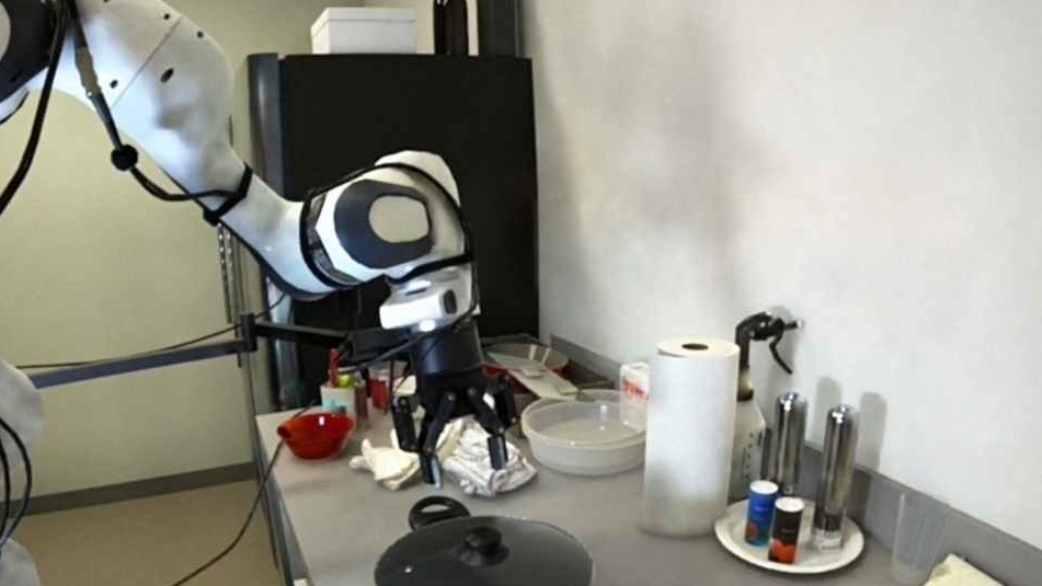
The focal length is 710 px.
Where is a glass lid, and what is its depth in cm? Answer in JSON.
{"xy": [493, 570], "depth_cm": 73.6}
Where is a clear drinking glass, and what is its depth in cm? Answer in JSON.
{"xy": [927, 530], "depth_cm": 78.0}
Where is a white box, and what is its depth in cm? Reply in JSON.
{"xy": [394, 38], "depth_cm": 162.4}
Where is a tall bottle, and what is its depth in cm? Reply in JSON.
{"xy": [445, 24], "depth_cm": 165.3}
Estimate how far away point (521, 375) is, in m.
1.508
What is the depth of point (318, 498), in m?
1.215
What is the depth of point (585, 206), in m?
1.635
